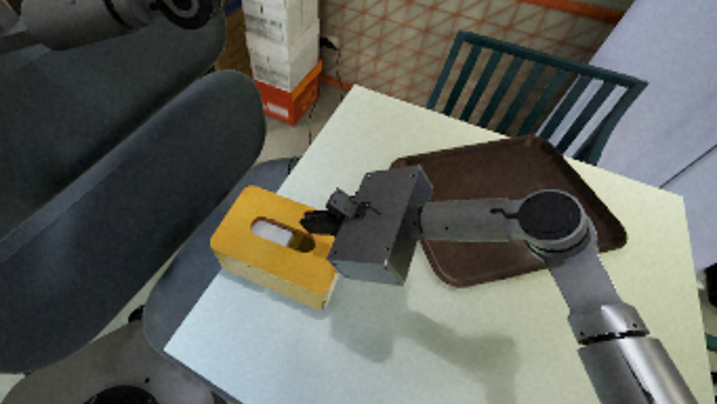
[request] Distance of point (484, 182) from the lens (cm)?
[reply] 77.6 cm
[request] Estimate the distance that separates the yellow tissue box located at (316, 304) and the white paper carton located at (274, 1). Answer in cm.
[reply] 121.3 cm
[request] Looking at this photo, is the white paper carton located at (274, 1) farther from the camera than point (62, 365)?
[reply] Yes
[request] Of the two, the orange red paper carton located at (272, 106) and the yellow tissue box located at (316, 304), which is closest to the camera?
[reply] The yellow tissue box
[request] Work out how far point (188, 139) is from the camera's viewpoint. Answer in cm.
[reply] 71.6 cm
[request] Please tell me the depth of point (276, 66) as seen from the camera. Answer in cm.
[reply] 148.5 cm
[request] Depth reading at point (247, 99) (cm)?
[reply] 85.1 cm
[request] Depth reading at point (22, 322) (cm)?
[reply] 54.4 cm
